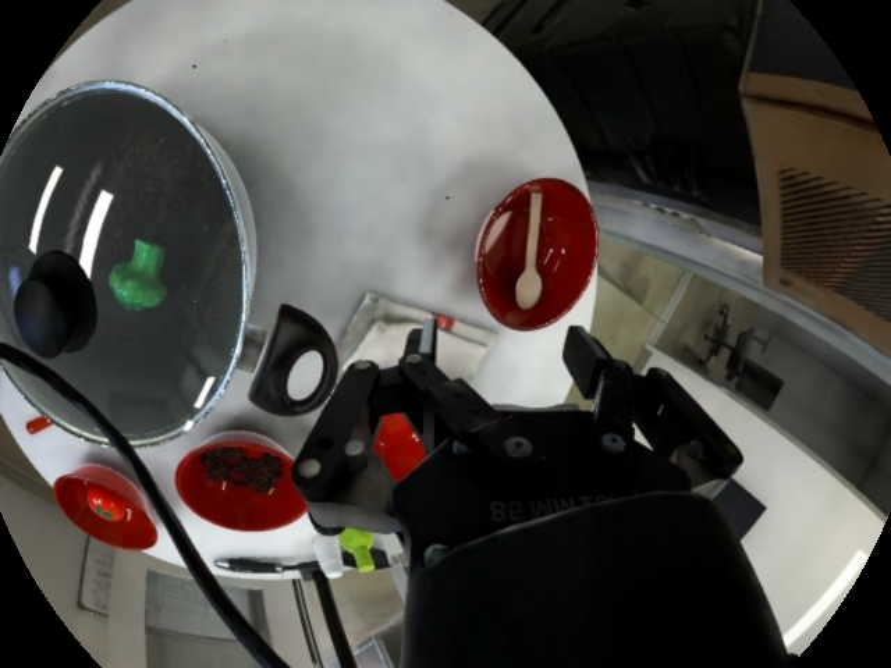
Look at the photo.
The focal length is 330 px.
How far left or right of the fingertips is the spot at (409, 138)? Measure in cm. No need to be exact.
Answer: left by 6 centimetres
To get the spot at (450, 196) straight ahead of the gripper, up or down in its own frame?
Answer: up
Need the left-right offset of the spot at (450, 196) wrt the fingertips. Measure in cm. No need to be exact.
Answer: left by 3 centimetres
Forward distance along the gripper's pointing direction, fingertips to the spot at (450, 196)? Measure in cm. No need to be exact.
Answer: ~18 centimetres
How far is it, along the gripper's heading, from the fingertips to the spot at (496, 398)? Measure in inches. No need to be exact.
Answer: ~8 inches
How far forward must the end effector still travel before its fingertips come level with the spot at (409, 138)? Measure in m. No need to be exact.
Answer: ~0.16 metres
